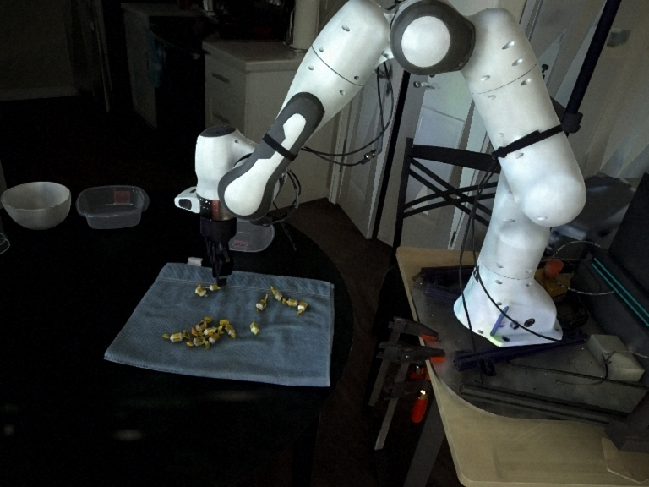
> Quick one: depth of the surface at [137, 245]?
As far as I can tell, the surface at [137, 245] is 1.26m from the camera.
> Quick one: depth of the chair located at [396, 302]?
As far as I can tell, the chair located at [396, 302] is 1.63m from the camera.
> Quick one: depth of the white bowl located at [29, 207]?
As far as I can tell, the white bowl located at [29, 207] is 1.31m from the camera.
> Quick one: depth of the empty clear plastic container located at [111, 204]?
As far as I can tell, the empty clear plastic container located at [111, 204] is 1.41m from the camera.
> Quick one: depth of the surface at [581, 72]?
As far as I can tell, the surface at [581, 72] is 1.08m from the camera.
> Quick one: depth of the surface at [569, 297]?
As far as I can tell, the surface at [569, 297] is 1.22m from the camera.
